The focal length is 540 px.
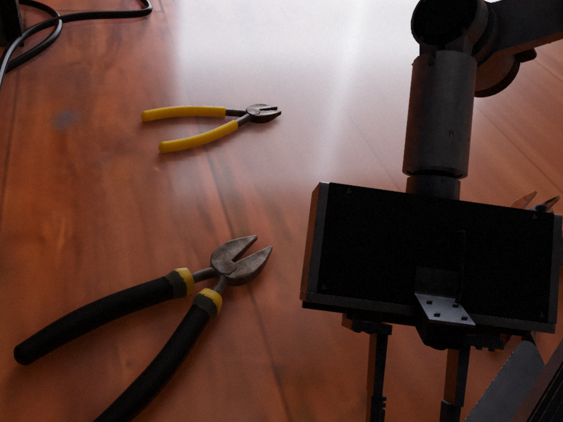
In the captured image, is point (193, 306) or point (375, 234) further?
point (193, 306)

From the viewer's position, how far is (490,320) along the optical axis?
338mm

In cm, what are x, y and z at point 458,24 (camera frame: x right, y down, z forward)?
(12.1, -12.8, 36.9)

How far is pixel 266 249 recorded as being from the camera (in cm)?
47.5

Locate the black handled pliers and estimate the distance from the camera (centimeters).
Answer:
(204, 309), 41.0 centimeters

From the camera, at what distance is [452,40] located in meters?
0.372

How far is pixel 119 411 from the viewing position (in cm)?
34.4

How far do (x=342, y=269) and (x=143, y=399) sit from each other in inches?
6.20

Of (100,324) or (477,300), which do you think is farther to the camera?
(100,324)

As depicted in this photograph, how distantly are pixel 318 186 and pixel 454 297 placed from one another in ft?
0.361

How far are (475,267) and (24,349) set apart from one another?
307mm

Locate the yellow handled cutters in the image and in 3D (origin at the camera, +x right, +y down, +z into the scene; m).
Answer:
(254,110), at (-0.032, -0.121, 0.645)

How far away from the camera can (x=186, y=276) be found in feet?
1.413

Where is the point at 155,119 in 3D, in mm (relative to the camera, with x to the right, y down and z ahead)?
(-147, -106, 623)

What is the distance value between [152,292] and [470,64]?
0.285 meters

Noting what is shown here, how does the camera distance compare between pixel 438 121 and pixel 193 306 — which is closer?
pixel 438 121

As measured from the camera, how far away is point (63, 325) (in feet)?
1.263

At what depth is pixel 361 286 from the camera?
33.6 cm

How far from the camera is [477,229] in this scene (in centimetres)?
34.6
